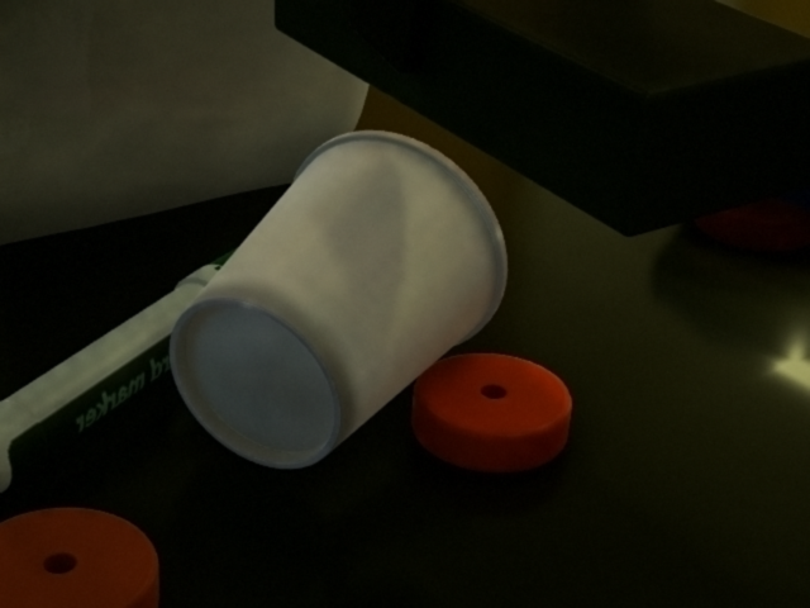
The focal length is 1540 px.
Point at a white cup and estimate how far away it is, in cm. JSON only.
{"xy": [338, 265], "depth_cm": 32.5}
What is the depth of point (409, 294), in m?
0.33
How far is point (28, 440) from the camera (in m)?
0.32
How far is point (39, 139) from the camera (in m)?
0.39
